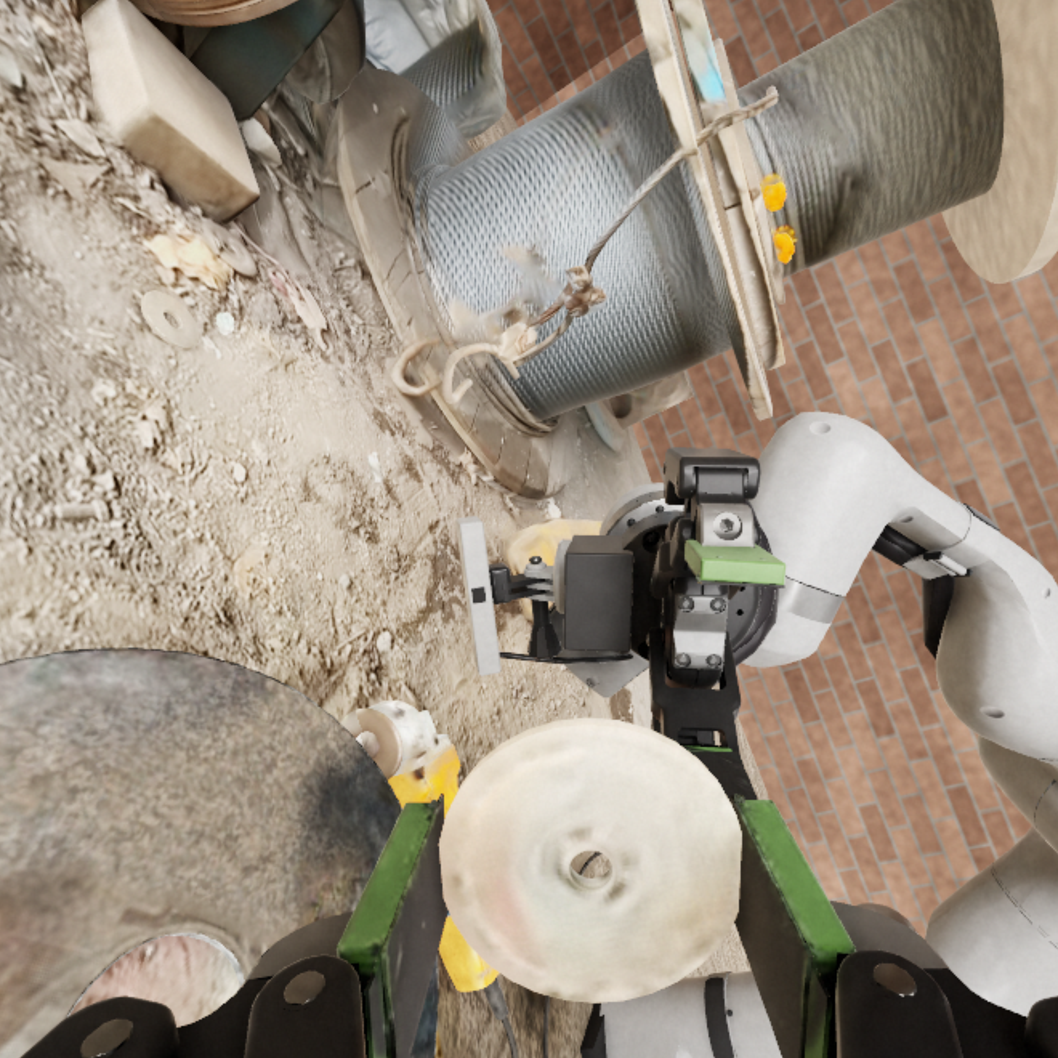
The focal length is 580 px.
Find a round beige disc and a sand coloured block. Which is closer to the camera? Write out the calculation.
Round beige disc: pixel (499, 908), depth ≈ 10.9 cm
Sand coloured block: pixel (193, 157), depth ≈ 53.8 cm
Comparison: 10.9 < 53.8
Answer: round beige disc
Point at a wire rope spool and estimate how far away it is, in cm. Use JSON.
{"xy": [949, 119], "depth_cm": 75.2}
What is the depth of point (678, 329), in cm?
90.0
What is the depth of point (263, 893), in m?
0.327
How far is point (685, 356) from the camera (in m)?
0.969
